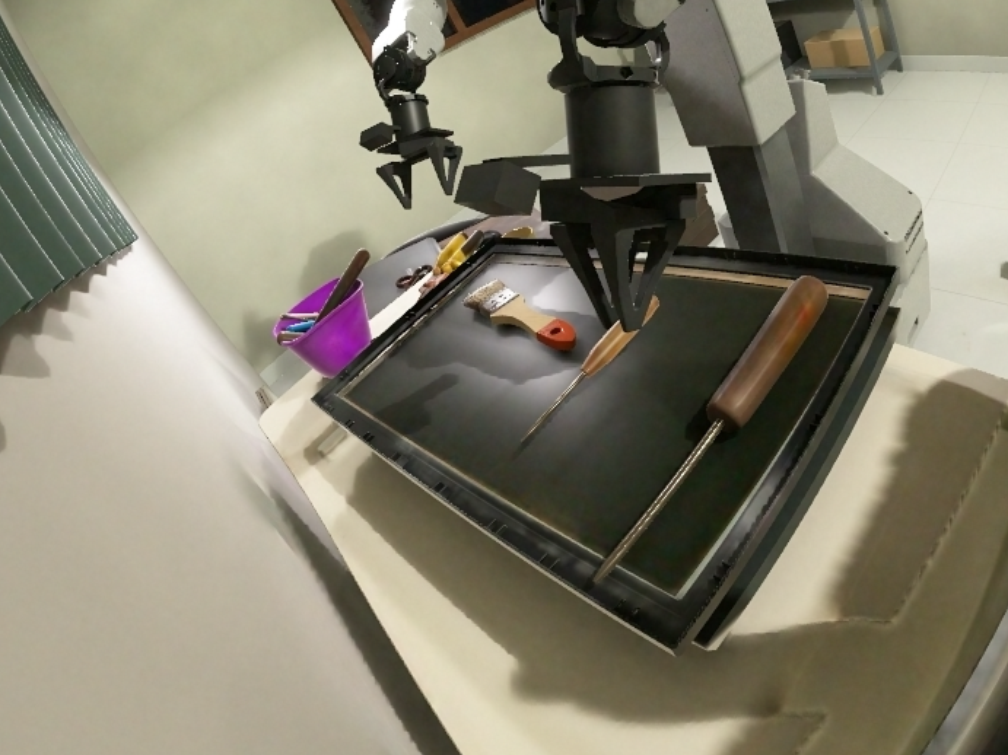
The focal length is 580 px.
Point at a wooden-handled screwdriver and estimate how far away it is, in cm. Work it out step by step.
Position in the image: (617, 343)
Opposite edges: (520, 441), (622, 331)
Size in pixels = sqrt((622 - 520)^2 + (441 - 331)^2) = 150 px
Real size: about 9.9 cm
Depth = focal length * real size / size in pixels = 580 * 9.9 / 150 = 38.3 cm
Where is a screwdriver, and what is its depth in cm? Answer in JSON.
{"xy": [766, 356], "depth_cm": 29.6}
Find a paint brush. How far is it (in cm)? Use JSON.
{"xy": [550, 334], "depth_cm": 43.1}
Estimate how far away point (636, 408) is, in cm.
34.3
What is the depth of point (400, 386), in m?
0.51
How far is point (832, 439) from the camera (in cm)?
27.6
